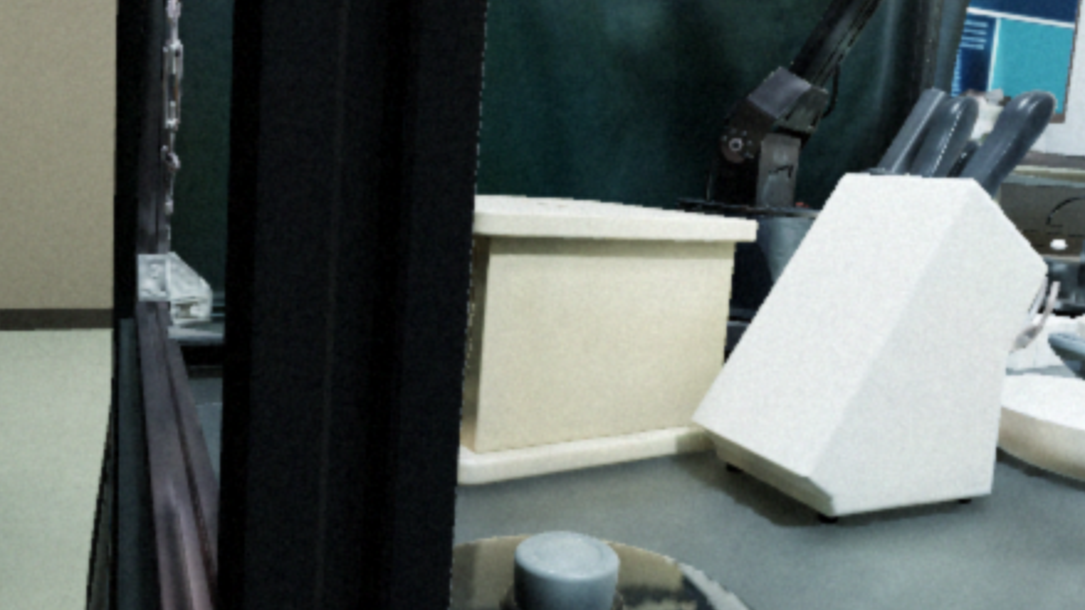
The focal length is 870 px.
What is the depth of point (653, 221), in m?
0.37
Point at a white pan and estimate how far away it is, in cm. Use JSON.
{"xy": [1078, 448], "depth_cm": 39.4}
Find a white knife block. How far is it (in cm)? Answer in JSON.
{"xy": [888, 312], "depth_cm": 33.2}
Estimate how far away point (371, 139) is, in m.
0.08
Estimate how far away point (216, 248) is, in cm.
65.9
